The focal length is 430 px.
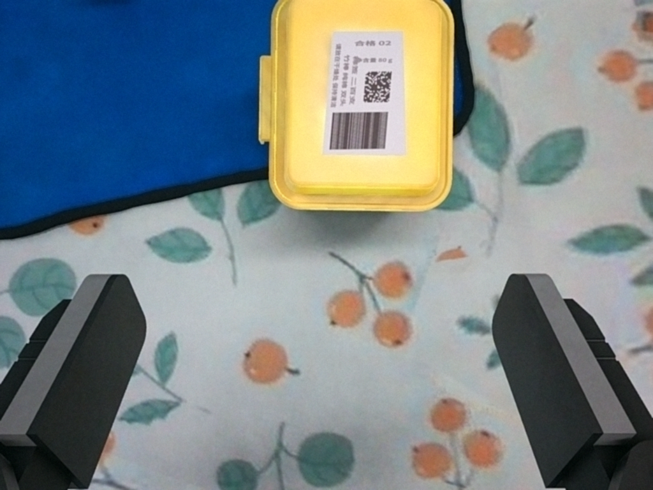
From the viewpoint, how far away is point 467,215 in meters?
0.244

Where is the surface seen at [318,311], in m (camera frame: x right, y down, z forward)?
(-0.004, 0.037, 0.242)

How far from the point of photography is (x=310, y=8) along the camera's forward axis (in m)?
0.166

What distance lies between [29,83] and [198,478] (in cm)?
23.6

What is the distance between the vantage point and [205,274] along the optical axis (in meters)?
0.240

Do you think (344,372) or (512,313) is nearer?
(512,313)

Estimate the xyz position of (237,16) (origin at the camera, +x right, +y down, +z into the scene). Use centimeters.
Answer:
(-4.9, -12.7, 24.1)

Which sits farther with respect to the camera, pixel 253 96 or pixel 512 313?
pixel 253 96

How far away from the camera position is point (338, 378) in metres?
0.241

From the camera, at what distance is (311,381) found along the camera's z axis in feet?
0.791

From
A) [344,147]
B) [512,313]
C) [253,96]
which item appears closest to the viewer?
[512,313]

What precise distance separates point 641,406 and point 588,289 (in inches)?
7.67

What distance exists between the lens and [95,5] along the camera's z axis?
23.8cm

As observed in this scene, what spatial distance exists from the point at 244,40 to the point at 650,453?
0.247 meters

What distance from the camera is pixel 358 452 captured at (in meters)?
0.241

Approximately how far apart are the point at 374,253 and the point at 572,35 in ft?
0.554

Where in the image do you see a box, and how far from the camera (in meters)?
(347, 86), 0.166 meters

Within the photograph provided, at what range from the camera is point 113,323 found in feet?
0.296
